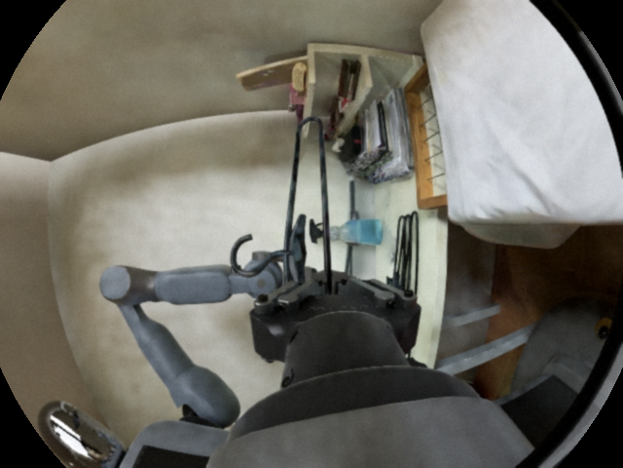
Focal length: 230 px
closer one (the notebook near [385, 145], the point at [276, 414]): The point at [276, 414]
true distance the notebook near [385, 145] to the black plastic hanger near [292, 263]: 19.3 inches
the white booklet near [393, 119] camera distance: 21.3 inches
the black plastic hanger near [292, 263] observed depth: 9.1 inches
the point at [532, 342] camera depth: 18.2 inches
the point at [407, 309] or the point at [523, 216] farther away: The point at [523, 216]
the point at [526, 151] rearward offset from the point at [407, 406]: 5.1 inches
